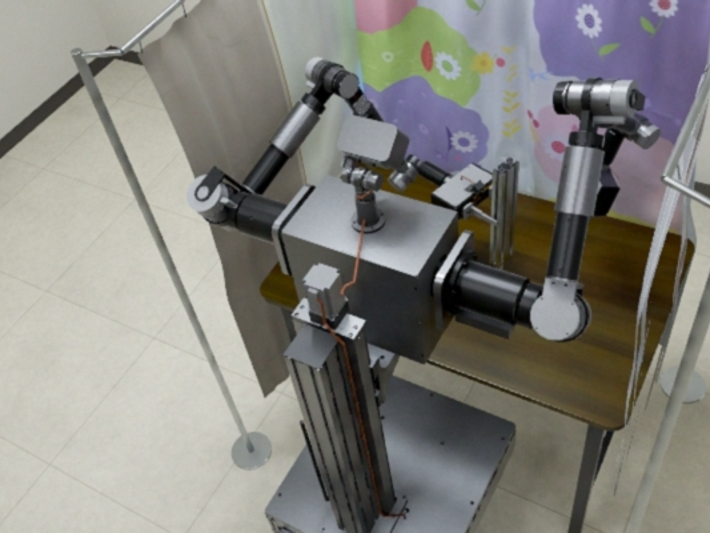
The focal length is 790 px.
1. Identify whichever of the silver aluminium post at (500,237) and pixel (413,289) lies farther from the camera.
The silver aluminium post at (500,237)
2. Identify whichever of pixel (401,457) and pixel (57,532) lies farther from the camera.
Pixel (57,532)
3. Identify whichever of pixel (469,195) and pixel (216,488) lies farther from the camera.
Pixel (216,488)
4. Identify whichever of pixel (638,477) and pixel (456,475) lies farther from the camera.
Pixel (638,477)
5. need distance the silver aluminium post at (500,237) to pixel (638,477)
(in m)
1.05 m
